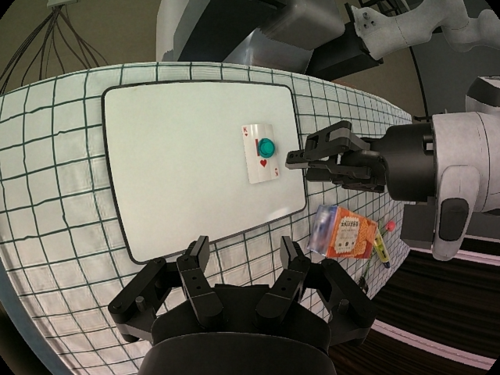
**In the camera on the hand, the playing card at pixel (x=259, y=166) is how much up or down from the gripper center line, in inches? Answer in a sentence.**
Moving 2.1 inches up aligns it.

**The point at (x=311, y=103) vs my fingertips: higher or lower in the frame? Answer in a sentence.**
In the frame, the point at (x=311, y=103) appears higher than the fingertips.

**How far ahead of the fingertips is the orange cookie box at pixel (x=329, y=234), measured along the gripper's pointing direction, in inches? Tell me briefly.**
Close to 6.5 inches.

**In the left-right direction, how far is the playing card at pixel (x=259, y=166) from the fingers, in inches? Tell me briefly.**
Should be 0.7 inches right.

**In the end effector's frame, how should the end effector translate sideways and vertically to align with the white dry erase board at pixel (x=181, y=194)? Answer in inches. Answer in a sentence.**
Shift 3.2 inches left and 1.0 inches up.

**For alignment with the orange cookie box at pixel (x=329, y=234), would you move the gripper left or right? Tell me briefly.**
right

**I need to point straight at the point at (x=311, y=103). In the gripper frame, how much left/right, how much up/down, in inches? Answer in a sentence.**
It's 4.9 inches right and 6.7 inches up.

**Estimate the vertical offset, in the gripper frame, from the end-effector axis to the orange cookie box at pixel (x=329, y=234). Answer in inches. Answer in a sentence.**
Move the gripper 2.8 inches down.

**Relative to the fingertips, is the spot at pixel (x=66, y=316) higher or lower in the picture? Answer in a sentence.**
In the picture, the spot at pixel (x=66, y=316) appears lower than the fingertips.

